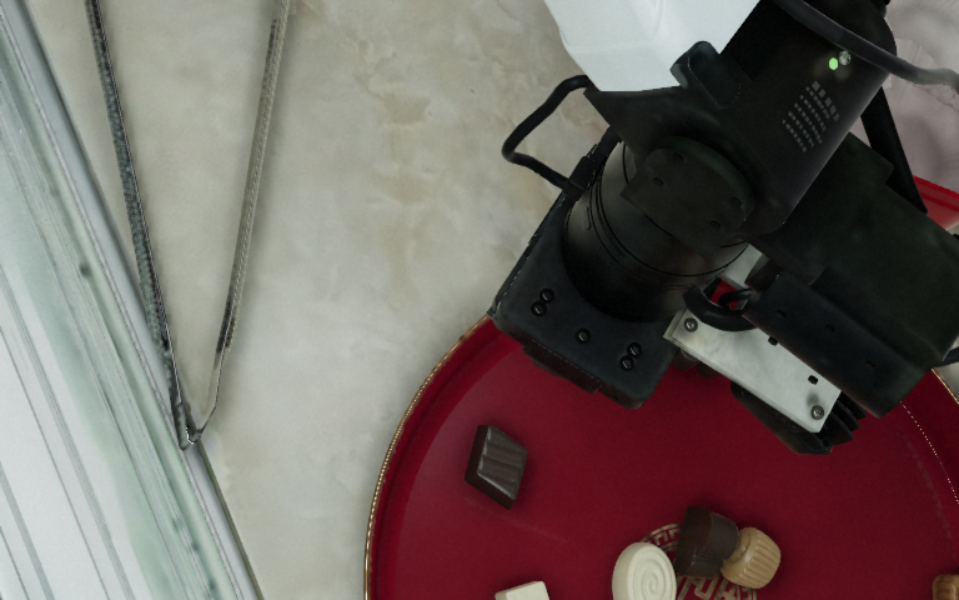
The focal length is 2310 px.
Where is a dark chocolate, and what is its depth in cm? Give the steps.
Location: (492, 454)
Opposite edges: (488, 496), (504, 433)
Size in the image = √((504 - 488)² + (496 - 433)²) = 65 px
Physical size ≈ 2.8 cm
Depth = focal length · physical size / size in the image = 2310 · 2.8 / 65 = 99.5 cm
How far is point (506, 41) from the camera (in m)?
1.047
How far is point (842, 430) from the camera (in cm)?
88.2
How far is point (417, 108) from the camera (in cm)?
102.8
